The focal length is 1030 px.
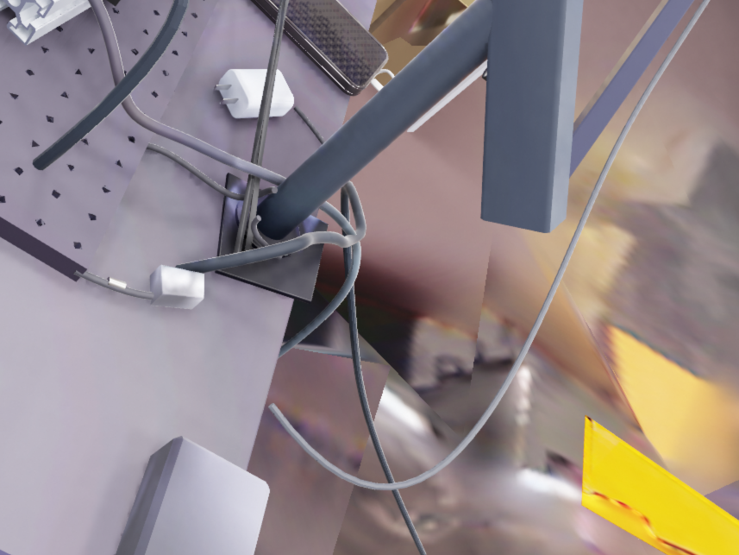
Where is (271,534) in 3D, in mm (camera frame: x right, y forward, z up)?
(-143, 1500, -372)

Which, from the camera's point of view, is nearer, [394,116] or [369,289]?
[394,116]

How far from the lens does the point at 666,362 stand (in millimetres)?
2434

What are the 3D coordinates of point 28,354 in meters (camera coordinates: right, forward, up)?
(-0.191, 0.576, -0.043)

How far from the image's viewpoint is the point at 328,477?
1618mm

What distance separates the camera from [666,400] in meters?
2.359

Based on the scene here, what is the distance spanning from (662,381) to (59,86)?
1.965m

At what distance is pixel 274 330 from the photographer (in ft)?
2.308

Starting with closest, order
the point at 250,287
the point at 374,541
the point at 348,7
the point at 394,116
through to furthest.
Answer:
the point at 394,116 → the point at 250,287 → the point at 348,7 → the point at 374,541

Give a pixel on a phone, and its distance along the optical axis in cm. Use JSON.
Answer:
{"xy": [346, 56], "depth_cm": 89.2}

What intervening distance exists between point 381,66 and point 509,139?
34.5cm

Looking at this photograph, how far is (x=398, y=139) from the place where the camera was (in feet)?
7.103

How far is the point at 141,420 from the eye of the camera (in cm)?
60.2

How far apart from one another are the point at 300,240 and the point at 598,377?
1656 mm

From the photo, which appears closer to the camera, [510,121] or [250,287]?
[510,121]

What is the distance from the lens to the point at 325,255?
6.074 feet

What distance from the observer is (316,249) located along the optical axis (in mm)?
764

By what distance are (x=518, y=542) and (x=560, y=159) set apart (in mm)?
1347
